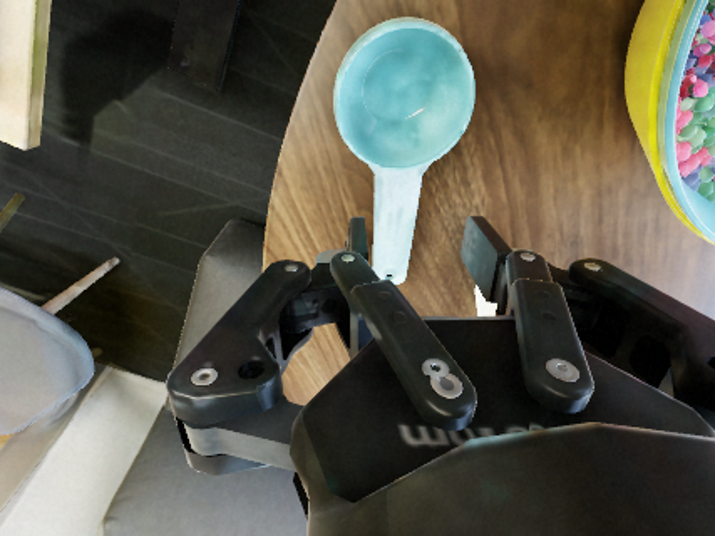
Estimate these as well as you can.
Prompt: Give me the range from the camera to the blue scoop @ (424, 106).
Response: 0.190m

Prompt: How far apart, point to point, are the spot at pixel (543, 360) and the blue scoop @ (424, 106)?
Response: 0.151m

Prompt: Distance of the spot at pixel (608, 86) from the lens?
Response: 0.191m

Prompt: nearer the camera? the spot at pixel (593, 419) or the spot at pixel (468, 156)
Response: the spot at pixel (593, 419)

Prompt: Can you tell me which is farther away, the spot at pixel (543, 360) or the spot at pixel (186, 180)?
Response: the spot at pixel (186, 180)

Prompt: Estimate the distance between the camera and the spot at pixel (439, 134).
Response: 0.186m

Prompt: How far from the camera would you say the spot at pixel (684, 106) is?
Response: 0.151m

